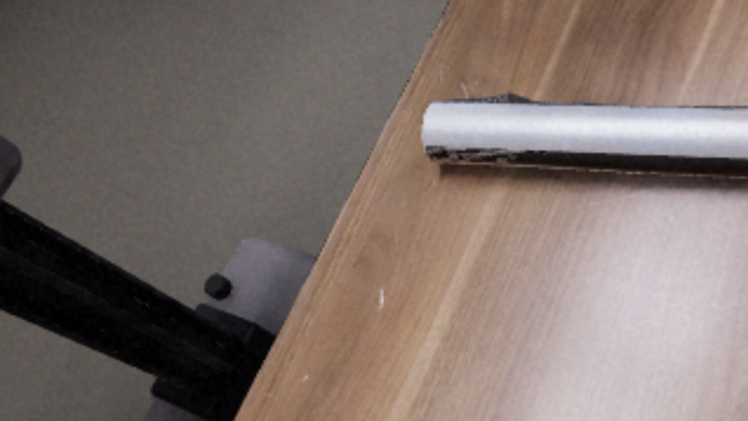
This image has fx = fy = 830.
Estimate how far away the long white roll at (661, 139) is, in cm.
55.7
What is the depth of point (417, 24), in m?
1.88
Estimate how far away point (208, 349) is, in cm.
122.2
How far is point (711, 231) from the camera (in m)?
0.55
